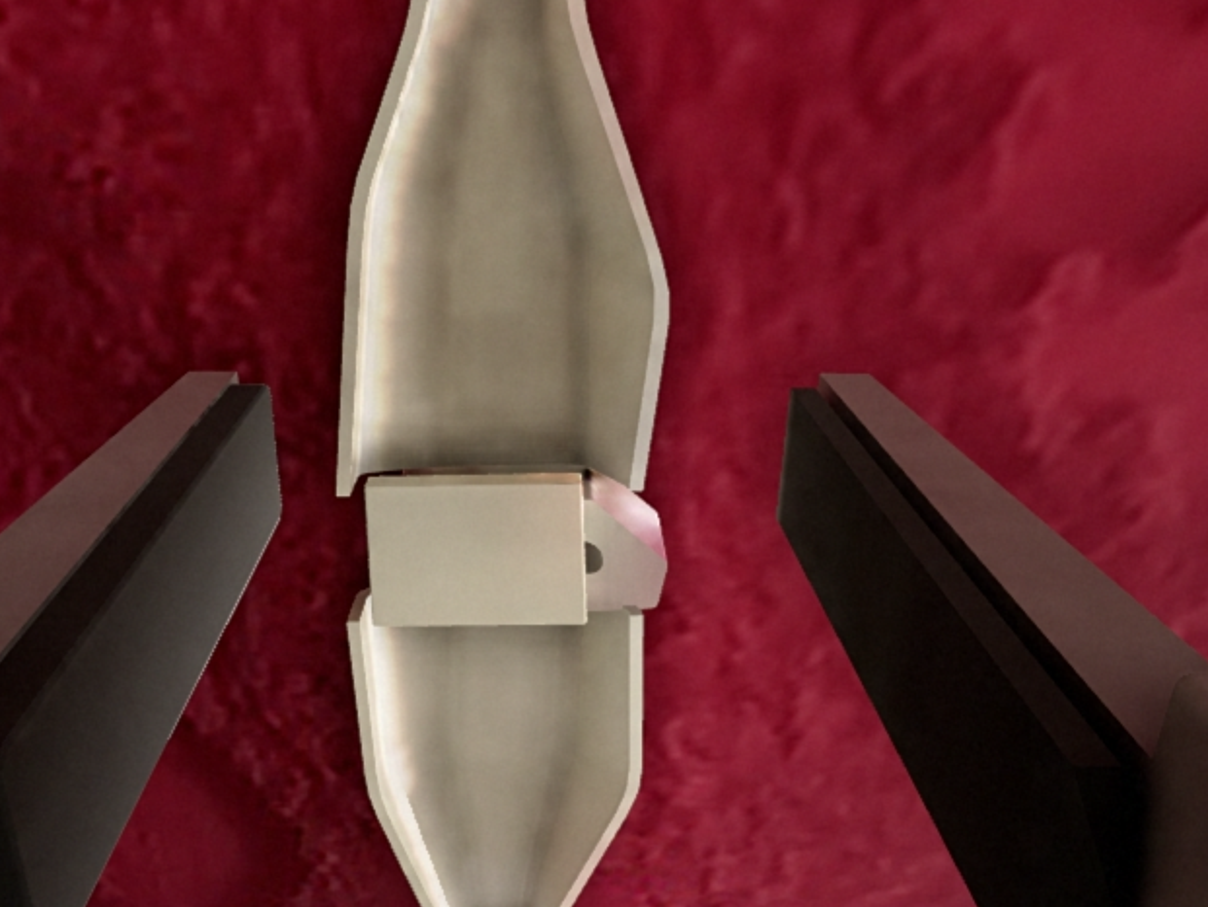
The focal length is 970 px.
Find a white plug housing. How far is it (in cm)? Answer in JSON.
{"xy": [498, 713], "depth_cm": 11.9}
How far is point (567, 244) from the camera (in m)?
0.097
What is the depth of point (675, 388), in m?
0.106
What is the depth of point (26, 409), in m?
0.109
